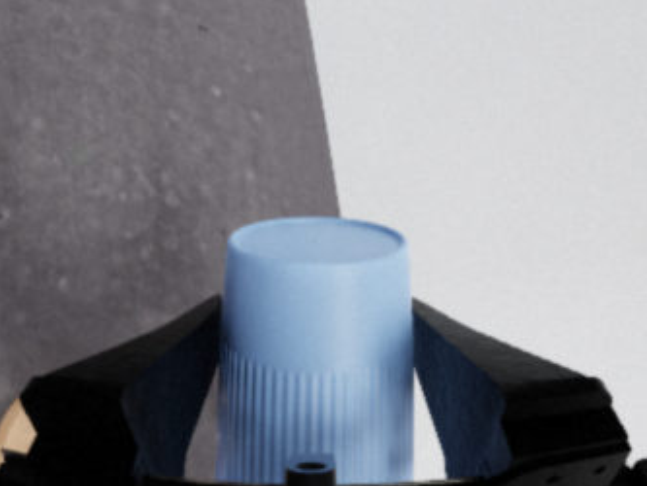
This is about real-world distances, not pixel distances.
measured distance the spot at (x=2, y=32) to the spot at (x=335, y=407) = 36.2 cm
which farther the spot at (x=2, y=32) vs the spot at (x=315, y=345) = The spot at (x=2, y=32)
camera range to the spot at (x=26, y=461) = 10.3 cm
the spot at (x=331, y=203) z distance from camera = 73.1 cm
